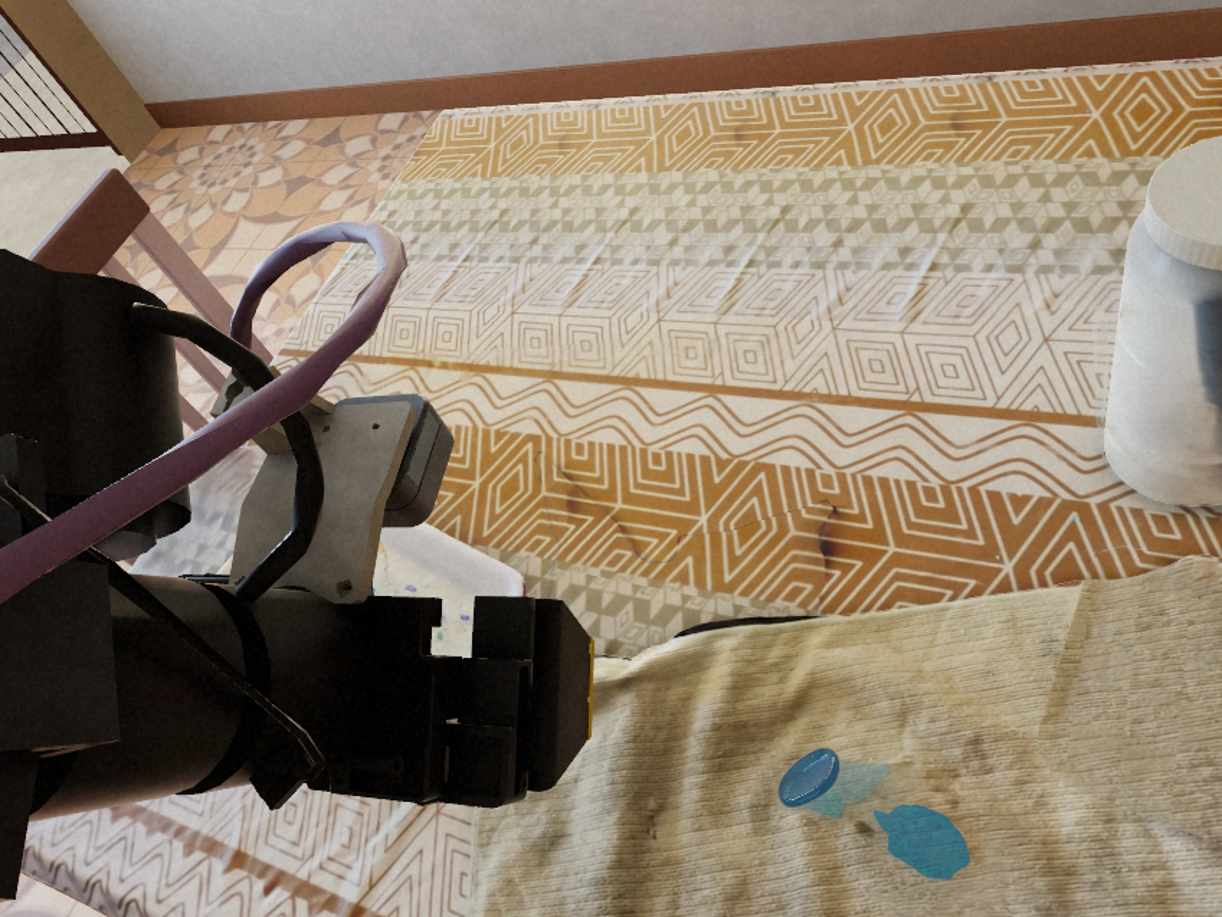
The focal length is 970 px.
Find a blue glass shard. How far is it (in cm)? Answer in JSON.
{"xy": [930, 842], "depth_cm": 52.0}
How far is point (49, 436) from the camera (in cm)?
22.2
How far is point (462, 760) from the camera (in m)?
0.299
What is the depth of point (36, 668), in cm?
17.4
